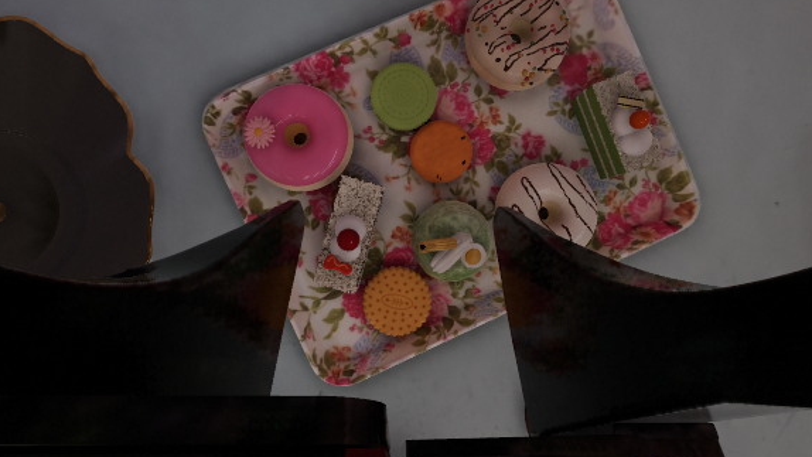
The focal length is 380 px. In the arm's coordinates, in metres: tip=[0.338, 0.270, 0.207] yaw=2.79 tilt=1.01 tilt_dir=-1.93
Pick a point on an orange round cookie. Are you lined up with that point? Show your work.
Orange round cookie: pixel (389, 309)
Spot straight below the gripper: (393, 214)
Offset right in the picture ≈ -0.002 m
Offset up in the picture ≈ -0.066 m
Picture right, in the arm's axes = (cos(yaw), sin(yaw)) = (cos(2.79), sin(2.79)) = (-0.939, 0.344)
Picture up, in the arm's axes = (-sin(yaw), cos(yaw)) = (-0.344, -0.939)
Move = offset right × picture right + offset up × picture up = -0.002 × (-0.939, 0.344) + (-0.066) × (-0.344, -0.939) = (0.025, 0.061) m
Target = tip + move = (0.338, 0.270) + (0.025, 0.061) = (0.363, 0.331) m
Distance to move = √(0.025² + 0.061²) = 0.066 m
Lined up (within 0.02 m)? 0.066 ≥ 0.02, so no
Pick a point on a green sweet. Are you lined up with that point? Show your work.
Green sweet: pixel (447, 238)
Spot straight below the gripper: (393, 214)
Offset right in the picture ≈ 0.033 m
Offset up in the picture ≈ -0.015 m
Picture right, in the arm's axes = (cos(yaw), sin(yaw)) = (cos(2.79), sin(2.79)) = (-0.939, 0.344)
Picture up, in the arm's axes = (-sin(yaw), cos(yaw)) = (-0.344, -0.939)
Move = offset right × picture right + offset up × picture up = 0.033 × (-0.939, 0.344) + (-0.015) × (-0.344, -0.939) = (-0.026, 0.025) m
Target = tip + move = (0.338, 0.270) + (-0.026, 0.025) = (0.312, 0.295) m
Distance to move = √((-0.026)² + 0.025²) = 0.036 m
Lined up (within 0.02 m)? 0.036 ≥ 0.02, so no
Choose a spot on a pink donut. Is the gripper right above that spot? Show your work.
Pink donut: pixel (323, 125)
Spot straight below the gripper: (393, 214)
Offset right in the picture ≈ -0.046 m
Offset up in the picture ≈ 0.056 m
Picture right, in the arm's axes = (cos(yaw), sin(yaw)) = (cos(2.79), sin(2.79)) = (-0.939, 0.344)
Picture up, in the arm's axes = (-sin(yaw), cos(yaw)) = (-0.344, -0.939)
Move = offset right × picture right + offset up × picture up = -0.046 × (-0.939, 0.344) + 0.056 × (-0.344, -0.939) = (0.024, -0.068) m
Target = tip + move = (0.338, 0.270) + (0.024, -0.068) = (0.362, 0.202) m
Distance to move = √(0.024² + (-0.068)²) = 0.072 m
Lined up (within 0.02 m)? 0.072 ≥ 0.02, so no
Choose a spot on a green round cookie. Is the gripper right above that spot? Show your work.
Green round cookie: pixel (393, 88)
Spot straight below the gripper: (393, 214)
Offset right in the picture ≈ -0.001 m
Offset up in the picture ≈ 0.088 m
Picture right, in the arm's axes = (cos(yaw), sin(yaw)) = (cos(2.79), sin(2.79)) = (-0.939, 0.344)
Picture up, in the arm's axes = (-sin(yaw), cos(yaw)) = (-0.344, -0.939)
Move = offset right × picture right + offset up × picture up = -0.001 × (-0.939, 0.344) + 0.088 × (-0.344, -0.939) = (-0.029, -0.083) m
Target = tip + move = (0.338, 0.270) + (-0.029, -0.083) = (0.309, 0.187) m
Distance to move = √((-0.029)² + (-0.083)²) = 0.088 m
Lined up (within 0.02 m)? 0.088 ≥ 0.02, so no
